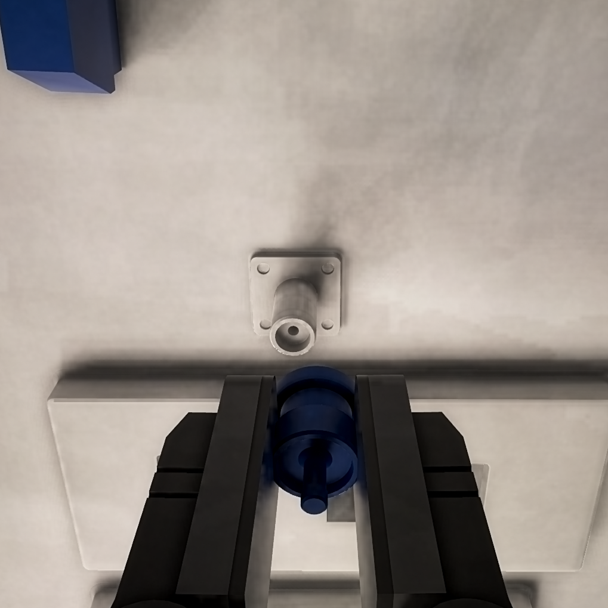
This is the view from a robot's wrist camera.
What depth would a depth sensor at the camera report for the spot at (278, 373)?

14.6 centimeters

What depth would a depth sensor at the camera report for the spot at (55, 285)?

13.7 centimeters

What depth would a depth sensor at the camera report for the spot at (376, 183)?

12.5 centimeters

What depth would a depth sensor at the camera report for the spot at (469, 583)?

7.1 centimeters

What depth would a depth sensor at the camera report for the spot at (471, 301)?

13.6 centimeters

What depth would a depth sensor at the camera report for the spot at (339, 173)?

12.4 centimeters

Depth of the spot at (57, 141) from the viewer?

12.3 centimeters

